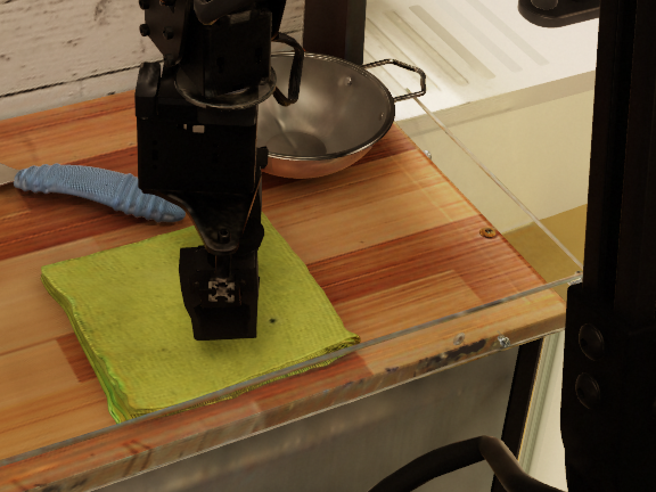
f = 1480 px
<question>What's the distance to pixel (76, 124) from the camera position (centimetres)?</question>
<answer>75.6</answer>
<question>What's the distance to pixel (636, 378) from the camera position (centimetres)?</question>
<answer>34.0</answer>
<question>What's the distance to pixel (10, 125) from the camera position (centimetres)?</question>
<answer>75.2</answer>
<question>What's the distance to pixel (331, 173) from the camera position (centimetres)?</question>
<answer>73.7</answer>
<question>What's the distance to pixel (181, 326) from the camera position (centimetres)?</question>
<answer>63.3</answer>
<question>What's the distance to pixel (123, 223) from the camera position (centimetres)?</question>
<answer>69.6</answer>
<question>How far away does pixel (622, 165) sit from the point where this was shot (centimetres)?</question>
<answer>33.2</answer>
